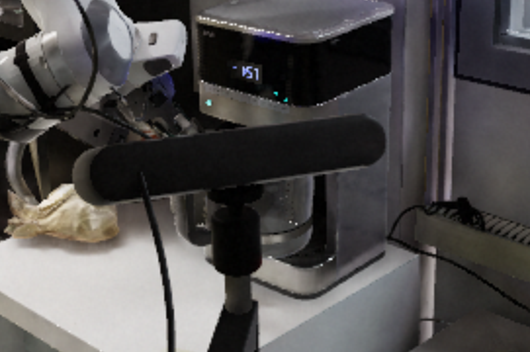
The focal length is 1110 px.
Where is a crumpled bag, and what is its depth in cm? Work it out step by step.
Location: (59, 206)
Endpoints: (11, 209), (116, 215)
Apparent size = sqrt((116 - 11)^2 + (215 - 209)^2) = 105 px
Physical size: about 15.7 cm
Depth = focal length * physical size / apparent size = 1110 * 15.7 / 105 = 166.0 cm
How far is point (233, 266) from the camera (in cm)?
61.3
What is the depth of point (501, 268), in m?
1.58
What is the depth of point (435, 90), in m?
1.61
